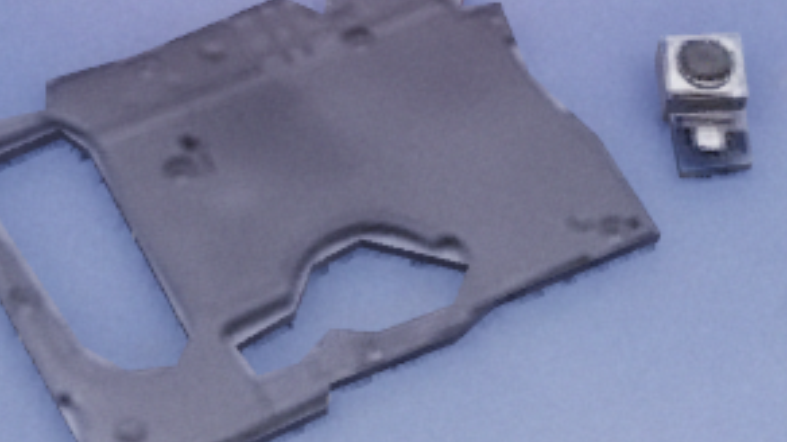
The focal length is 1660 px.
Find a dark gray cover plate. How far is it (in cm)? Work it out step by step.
Pixel: (235, 136)
Edge pixels: (19, 335), (528, 68)
Apparent span = sqrt((528 - 19)^2 + (335 - 68)^2) = 575 px
True span: about 6.1 cm
Distance from the camera = focal length * true span / apparent span = 1660 * 6.1 / 575 = 17.6 cm
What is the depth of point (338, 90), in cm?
18.0
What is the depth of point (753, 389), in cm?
17.2
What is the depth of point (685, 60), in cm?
18.6
